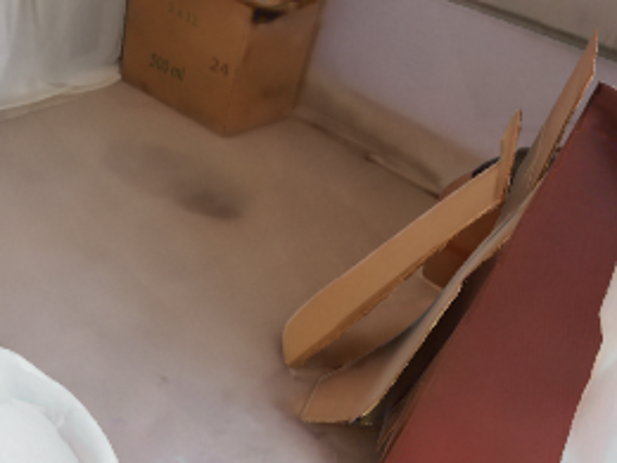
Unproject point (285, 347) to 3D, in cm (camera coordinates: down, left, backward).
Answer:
(26.1, 5.7, -160.9)

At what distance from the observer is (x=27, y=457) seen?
98.4cm

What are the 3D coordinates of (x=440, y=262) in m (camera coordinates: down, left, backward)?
(0.089, -0.320, -1.964)

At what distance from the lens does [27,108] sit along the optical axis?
2267mm

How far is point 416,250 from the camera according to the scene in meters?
1.369

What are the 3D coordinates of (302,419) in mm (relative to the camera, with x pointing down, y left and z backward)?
(380, 18, -1454)

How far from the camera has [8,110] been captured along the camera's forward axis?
7.196 ft

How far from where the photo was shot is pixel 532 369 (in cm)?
105.6

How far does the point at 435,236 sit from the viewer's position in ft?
4.411

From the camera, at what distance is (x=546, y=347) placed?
1.037 m

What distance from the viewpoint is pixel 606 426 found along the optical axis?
0.816 meters

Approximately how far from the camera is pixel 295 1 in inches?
94.40
